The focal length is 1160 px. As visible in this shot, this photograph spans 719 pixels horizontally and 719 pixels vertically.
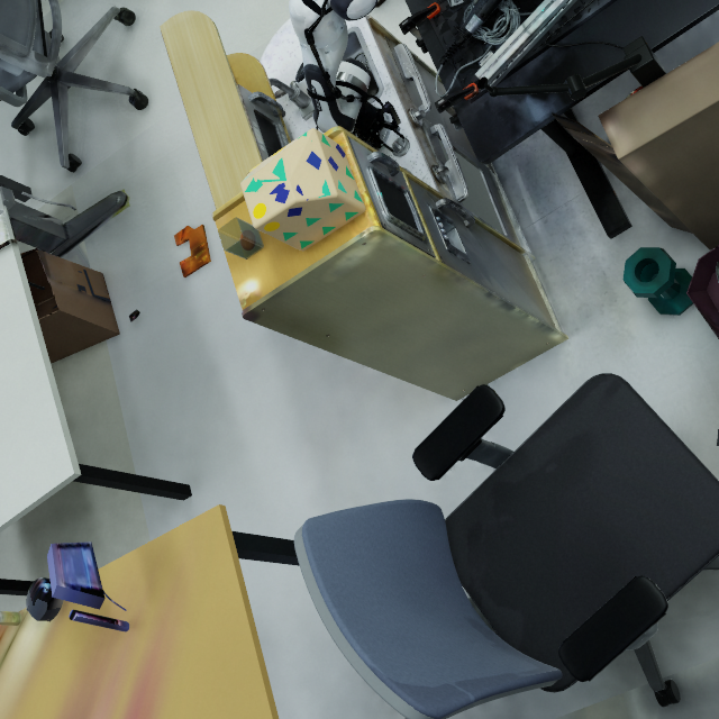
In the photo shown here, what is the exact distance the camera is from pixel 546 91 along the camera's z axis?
7.819 feet

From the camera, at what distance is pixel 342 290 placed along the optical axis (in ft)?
8.584

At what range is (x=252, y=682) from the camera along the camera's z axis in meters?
2.471

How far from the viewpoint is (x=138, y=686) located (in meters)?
2.637

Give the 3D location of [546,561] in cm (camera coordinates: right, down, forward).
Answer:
(42.4, 45.7, 263.2)

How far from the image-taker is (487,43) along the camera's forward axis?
2.756 metres

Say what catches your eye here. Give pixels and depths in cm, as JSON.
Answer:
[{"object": "desk chair", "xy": [28, 35], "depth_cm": 403.5}, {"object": "beige patterned block", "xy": [291, 184], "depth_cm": 236.9}]

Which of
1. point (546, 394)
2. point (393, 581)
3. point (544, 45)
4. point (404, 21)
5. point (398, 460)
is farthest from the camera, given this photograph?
point (398, 460)

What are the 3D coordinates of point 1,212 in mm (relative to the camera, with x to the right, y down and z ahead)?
(-1171, -480, 3801)

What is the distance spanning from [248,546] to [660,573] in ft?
3.053

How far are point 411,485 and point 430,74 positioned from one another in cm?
122.8

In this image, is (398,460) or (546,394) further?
(398,460)

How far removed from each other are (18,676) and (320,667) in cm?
96.4

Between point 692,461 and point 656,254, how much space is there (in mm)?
655

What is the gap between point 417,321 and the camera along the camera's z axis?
287.5 centimetres

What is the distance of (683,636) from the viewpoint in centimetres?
291.8

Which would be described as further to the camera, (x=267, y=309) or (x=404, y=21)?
(x=404, y=21)

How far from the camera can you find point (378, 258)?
2542mm
